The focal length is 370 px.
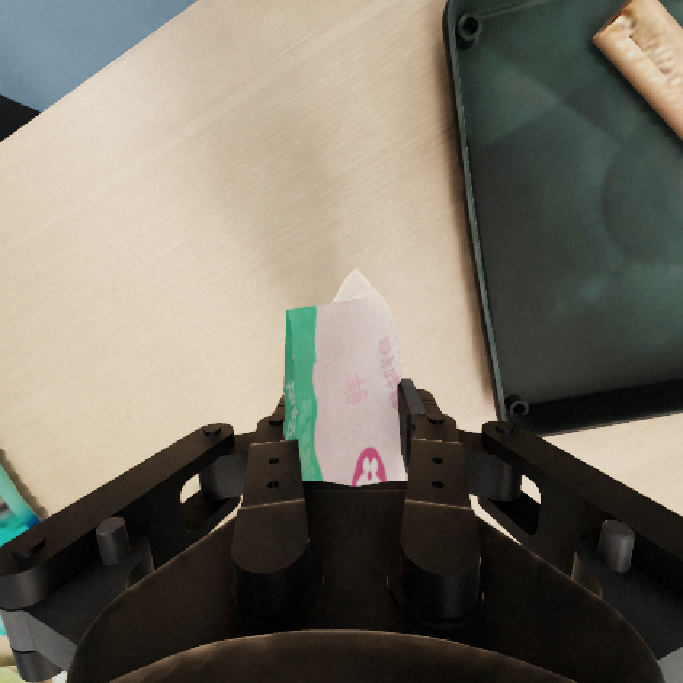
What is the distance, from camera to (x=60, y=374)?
29.4 centimetres

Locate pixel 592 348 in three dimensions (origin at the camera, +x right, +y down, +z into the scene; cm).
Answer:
(18.1, 0.3, 27.1)

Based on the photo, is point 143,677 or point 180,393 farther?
point 180,393

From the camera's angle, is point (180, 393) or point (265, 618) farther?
point (180, 393)

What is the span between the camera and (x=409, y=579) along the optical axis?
0.06m

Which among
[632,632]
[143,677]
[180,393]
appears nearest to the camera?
[143,677]

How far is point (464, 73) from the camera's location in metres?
0.23

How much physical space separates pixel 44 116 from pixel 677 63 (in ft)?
1.27

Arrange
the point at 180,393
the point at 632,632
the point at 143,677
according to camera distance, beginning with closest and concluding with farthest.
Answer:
the point at 143,677
the point at 632,632
the point at 180,393

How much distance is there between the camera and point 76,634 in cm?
6.0

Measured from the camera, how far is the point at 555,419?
0.26 metres

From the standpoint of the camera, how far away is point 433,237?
0.26 meters

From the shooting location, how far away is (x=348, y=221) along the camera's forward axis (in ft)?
0.85

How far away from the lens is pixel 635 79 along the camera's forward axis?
0.22 meters

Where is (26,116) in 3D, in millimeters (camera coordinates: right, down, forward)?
(-469, -336, 541)

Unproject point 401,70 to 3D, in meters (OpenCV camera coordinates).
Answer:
(0.037, -0.173, 0.234)

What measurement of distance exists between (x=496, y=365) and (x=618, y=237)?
0.12 m

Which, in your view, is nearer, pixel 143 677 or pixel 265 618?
pixel 143 677

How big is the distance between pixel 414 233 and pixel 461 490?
215mm

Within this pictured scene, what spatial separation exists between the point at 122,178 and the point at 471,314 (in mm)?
265

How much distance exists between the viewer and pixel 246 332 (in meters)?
0.28

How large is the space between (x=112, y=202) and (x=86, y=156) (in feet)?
0.11

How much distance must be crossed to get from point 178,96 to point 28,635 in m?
0.28
